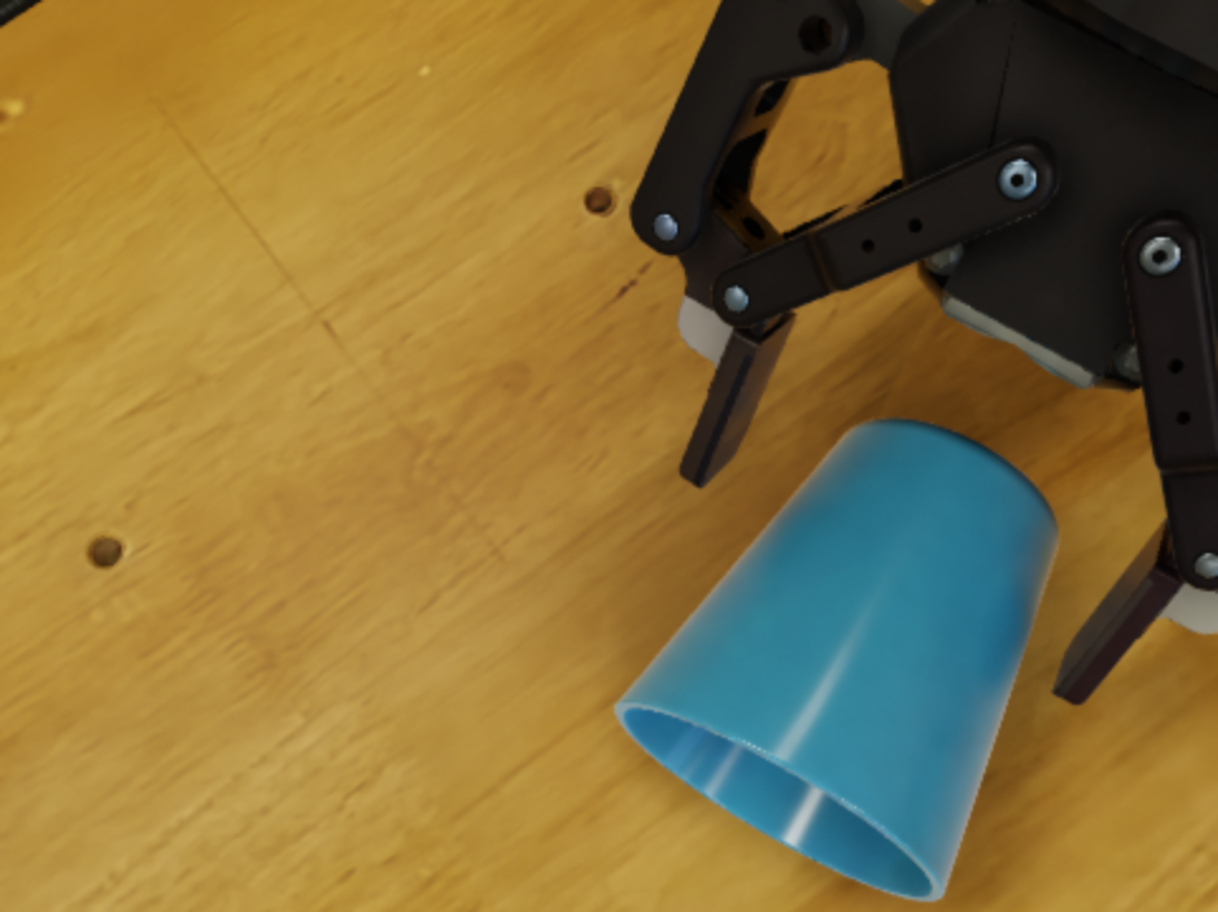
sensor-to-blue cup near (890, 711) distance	215 mm.
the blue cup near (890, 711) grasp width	62 mm.
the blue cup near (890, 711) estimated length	105 mm.
